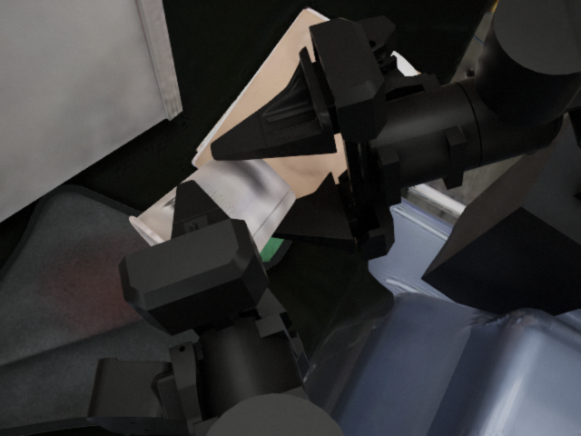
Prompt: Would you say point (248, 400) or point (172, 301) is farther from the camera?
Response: Point (172, 301) is deeper.

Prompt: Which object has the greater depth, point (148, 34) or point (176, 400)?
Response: Probably point (148, 34).

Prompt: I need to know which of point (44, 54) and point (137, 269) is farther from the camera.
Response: Point (44, 54) sits farther back.

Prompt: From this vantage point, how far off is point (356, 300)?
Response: 62.3 centimeters or so.

